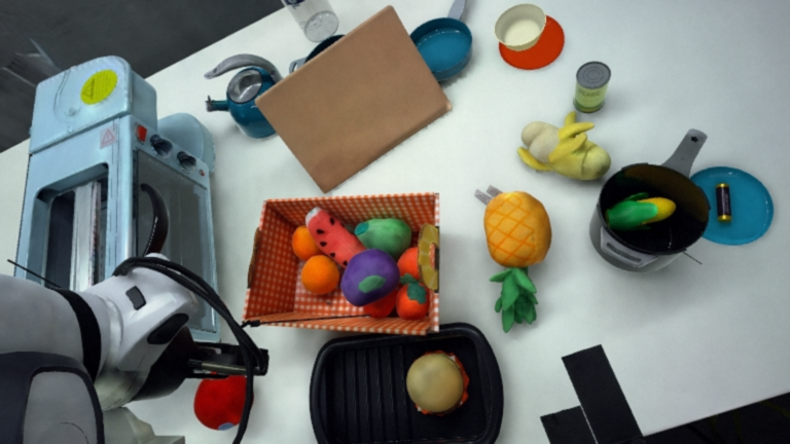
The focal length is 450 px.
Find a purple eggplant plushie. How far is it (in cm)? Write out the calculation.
Location: (381, 280)
Opposite edges: (341, 290), (395, 262)
Size in the image = √((395 − 341)² + (290 − 262)²) = 61 px
Real size ≈ 7.9 cm
Distance from the camera = focal length × real size / size in the image = 450 × 7.9 / 61 = 58.3 cm
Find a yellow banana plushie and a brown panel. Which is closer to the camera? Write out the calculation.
Yellow banana plushie: at (561, 145), depth ≈ 60.2 cm
Brown panel: at (392, 95), depth ≈ 70.4 cm
Comparison: 60.2 < 70.4
Answer: yellow banana plushie
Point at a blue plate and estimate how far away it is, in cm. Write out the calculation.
Location: (749, 209)
Opposite edges: (726, 166), (742, 244)
Size in the image = √((742 − 726)² + (244 − 166)²) = 80 px
Real size ≈ 10.0 cm
Distance from the camera = focal length × real size / size in the image = 450 × 10.0 / 80 = 56.2 cm
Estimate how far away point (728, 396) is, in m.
0.50
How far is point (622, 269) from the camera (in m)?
0.56
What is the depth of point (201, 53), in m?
0.95
